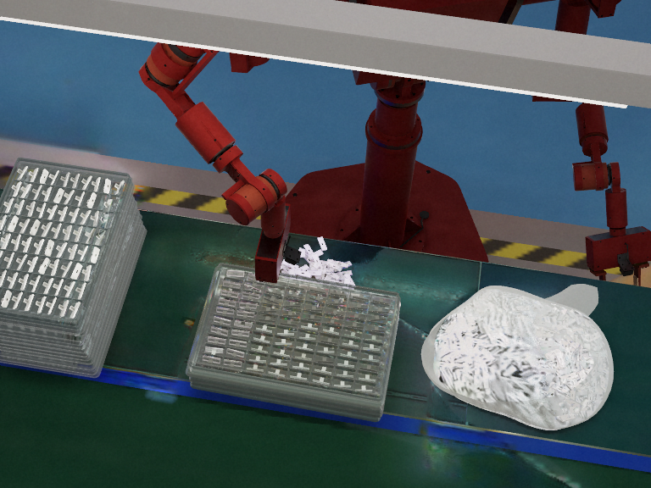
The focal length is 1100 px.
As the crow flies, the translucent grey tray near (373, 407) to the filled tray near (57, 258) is 0.69 m.
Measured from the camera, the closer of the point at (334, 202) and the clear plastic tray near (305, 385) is the clear plastic tray near (305, 385).
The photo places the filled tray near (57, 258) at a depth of 2.18 m.
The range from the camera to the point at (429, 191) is 3.27 m.
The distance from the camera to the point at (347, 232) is 3.16 m.
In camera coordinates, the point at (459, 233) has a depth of 3.18 m.
